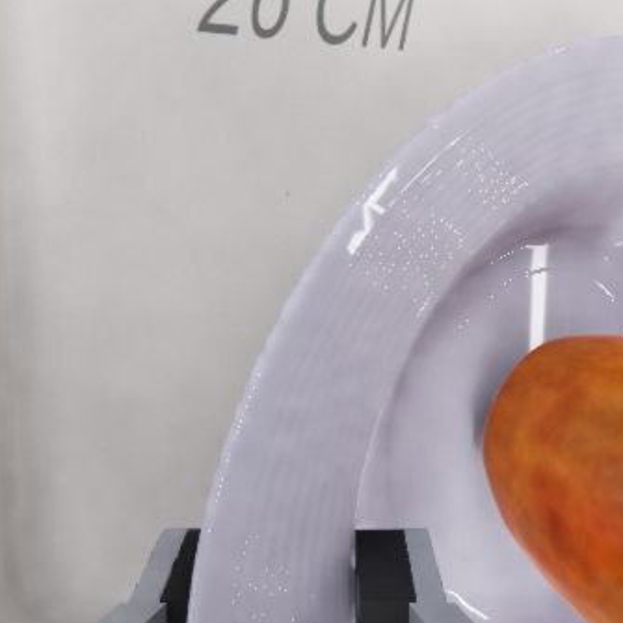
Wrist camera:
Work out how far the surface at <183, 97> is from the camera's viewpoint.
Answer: 0.127 m
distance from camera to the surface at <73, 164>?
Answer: 0.124 m
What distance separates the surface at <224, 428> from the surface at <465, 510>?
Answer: 0.077 m
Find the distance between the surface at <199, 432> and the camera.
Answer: 0.165 m
